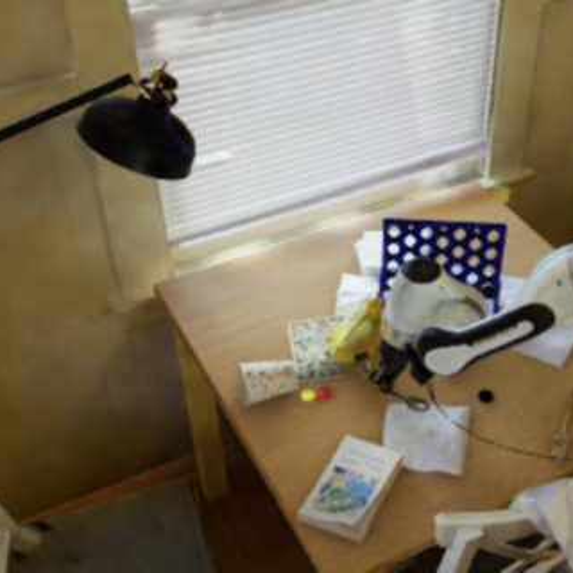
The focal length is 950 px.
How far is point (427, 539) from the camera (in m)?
1.696
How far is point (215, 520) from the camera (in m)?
2.612
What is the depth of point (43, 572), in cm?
190.4
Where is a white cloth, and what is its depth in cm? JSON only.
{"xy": [564, 509], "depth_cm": 154.3}
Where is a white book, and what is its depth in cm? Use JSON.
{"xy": [342, 491], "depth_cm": 173.7}
